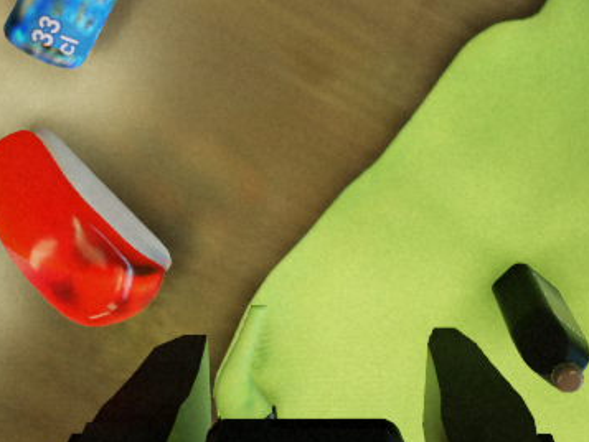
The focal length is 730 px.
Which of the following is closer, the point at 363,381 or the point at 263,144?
the point at 263,144

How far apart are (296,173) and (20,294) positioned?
4.00 inches

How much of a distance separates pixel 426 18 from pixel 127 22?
85 millimetres

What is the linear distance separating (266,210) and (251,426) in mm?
129

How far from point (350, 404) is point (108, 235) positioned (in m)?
0.107

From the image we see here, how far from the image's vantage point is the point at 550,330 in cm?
19.9

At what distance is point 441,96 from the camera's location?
0.689 feet

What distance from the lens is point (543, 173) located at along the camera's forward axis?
0.219m

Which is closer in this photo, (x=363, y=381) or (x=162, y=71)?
(x=162, y=71)

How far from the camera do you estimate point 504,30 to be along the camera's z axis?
0.655 feet

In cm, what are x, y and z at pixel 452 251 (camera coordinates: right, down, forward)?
(5.1, 1.0, 23.2)

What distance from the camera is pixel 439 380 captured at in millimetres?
149

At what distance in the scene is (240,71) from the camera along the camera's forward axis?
0.699 feet

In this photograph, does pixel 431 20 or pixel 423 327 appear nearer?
pixel 431 20

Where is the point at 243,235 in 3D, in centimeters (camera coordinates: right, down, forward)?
(-1.6, 0.4, 23.5)

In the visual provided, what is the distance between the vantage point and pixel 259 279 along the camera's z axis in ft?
0.791

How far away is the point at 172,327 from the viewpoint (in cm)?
25.0
